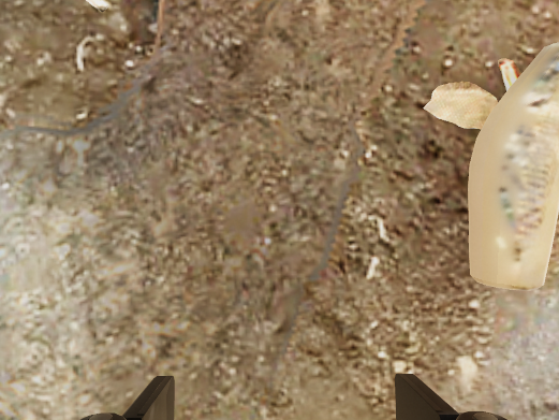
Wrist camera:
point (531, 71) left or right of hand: Right
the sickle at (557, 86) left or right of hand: Right
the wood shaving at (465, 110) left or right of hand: Right
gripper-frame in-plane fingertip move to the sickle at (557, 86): 14.3 cm to the right, then 13.4 cm up
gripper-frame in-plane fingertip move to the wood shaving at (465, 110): 11.4 cm to the right, then 13.5 cm up
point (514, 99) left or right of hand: Right
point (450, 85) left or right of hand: Right
